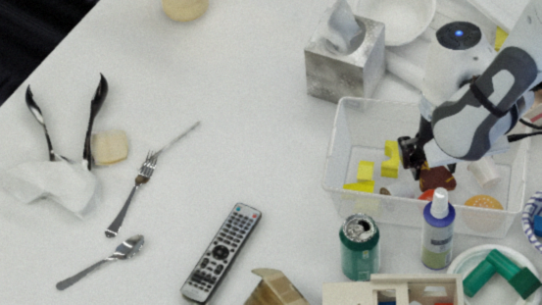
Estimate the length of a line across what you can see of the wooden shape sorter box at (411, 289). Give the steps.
Real size ≈ 21.4 cm
Endpoints: (322, 289), (463, 289)
Apparent size = 463 − 322 = 141 px
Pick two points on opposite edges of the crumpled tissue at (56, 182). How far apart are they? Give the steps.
Real size ≈ 17.0 cm
Endpoints: (10, 169), (99, 195)
Apparent size = √((99 − 10)² + (195 − 169)²) = 93 px
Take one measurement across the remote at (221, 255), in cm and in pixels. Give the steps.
Real size ≈ 5.4 cm
Endpoints: (207, 246), (234, 263)
Apparent size = √((234 − 207)² + (263 − 246)²) = 32 px
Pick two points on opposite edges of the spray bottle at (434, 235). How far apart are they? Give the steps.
Real size ≈ 5.0 cm
Endpoints: (421, 234), (452, 237)
Apparent size = √((452 − 421)² + (237 − 234)²) = 31 px
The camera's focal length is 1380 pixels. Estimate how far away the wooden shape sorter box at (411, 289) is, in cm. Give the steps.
Depth = focal length × real size / apparent size = 1380 × 21.4 / 141 = 209.4 cm
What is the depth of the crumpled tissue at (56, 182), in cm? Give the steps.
Depth = focal length × real size / apparent size = 1380 × 17.0 / 93 = 252.3 cm
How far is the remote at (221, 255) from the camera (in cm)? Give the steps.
Depth = focal length × real size / apparent size = 1380 × 5.4 / 32 = 232.9 cm
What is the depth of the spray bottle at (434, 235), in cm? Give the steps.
Depth = focal length × real size / apparent size = 1380 × 5.0 / 31 = 222.6 cm
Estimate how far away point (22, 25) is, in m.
3.690
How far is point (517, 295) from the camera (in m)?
2.232
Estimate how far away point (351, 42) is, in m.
2.483
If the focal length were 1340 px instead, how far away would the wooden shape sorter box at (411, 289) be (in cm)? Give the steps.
Depth = focal length × real size / apparent size = 1340 × 21.4 / 141 = 203.4 cm
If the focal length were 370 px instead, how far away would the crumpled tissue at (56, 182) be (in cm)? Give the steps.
Depth = focal length × real size / apparent size = 370 × 17.0 / 93 = 67.6 cm
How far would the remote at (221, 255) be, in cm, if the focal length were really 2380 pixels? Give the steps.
Depth = focal length × real size / apparent size = 2380 × 5.4 / 32 = 401.6 cm
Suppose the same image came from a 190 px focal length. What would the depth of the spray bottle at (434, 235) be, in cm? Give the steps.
Depth = focal length × real size / apparent size = 190 × 5.0 / 31 = 30.6 cm
